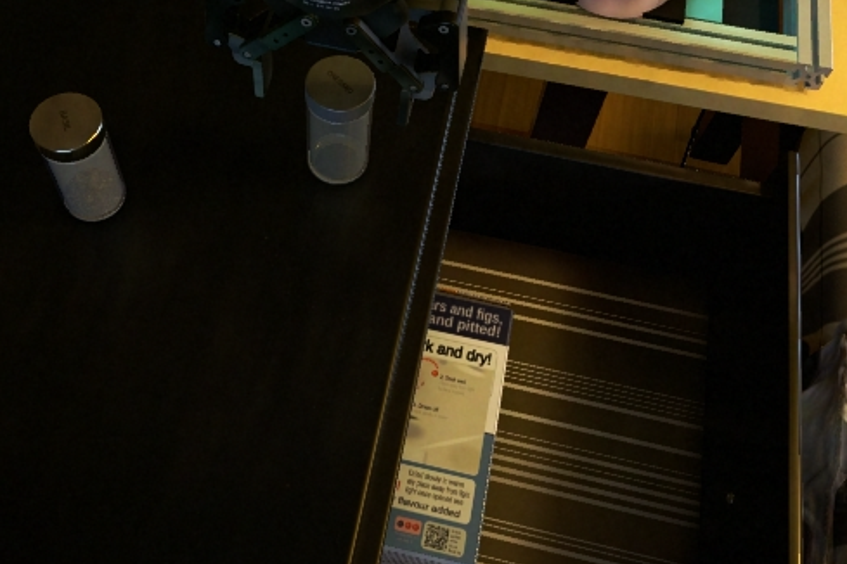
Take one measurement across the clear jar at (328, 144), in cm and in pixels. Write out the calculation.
True span: about 4.2 cm
Edge pixels: (306, 144), (368, 146)
Apparent span = sqrt((368 - 306)^2 + (146 - 144)^2) = 62 px
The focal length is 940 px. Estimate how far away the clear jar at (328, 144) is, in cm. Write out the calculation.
Distance from the camera = focal length * true span / apparent span = 940 * 4.2 / 62 = 63.7 cm
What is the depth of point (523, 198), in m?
0.801
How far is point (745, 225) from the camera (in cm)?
76.1
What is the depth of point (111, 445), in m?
0.571
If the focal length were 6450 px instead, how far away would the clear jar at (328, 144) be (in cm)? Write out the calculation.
Distance from the camera = focal length * true span / apparent span = 6450 * 4.2 / 62 = 436.9 cm
